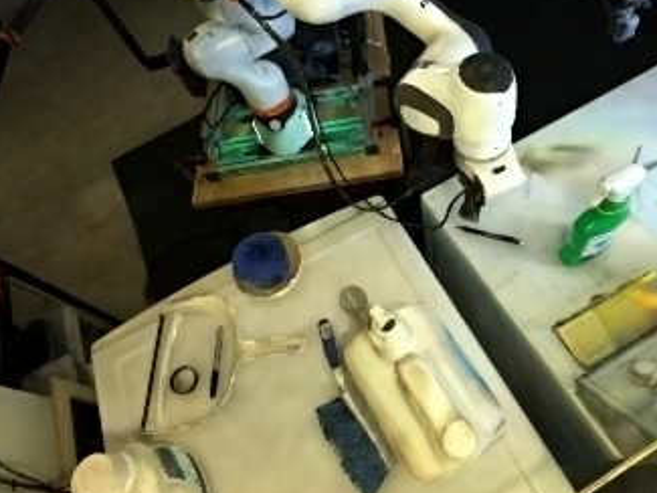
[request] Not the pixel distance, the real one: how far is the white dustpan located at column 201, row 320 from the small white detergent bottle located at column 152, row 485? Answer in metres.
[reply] 0.338 m
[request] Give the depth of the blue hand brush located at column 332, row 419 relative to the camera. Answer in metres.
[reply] 0.738 m
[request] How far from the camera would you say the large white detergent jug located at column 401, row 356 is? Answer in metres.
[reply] 0.601 m
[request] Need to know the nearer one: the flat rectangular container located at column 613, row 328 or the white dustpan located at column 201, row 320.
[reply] the flat rectangular container
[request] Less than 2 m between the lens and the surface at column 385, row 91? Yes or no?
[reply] yes
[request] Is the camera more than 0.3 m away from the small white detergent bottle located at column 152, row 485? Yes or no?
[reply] yes
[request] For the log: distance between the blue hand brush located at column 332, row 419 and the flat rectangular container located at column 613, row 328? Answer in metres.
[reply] 0.529 m
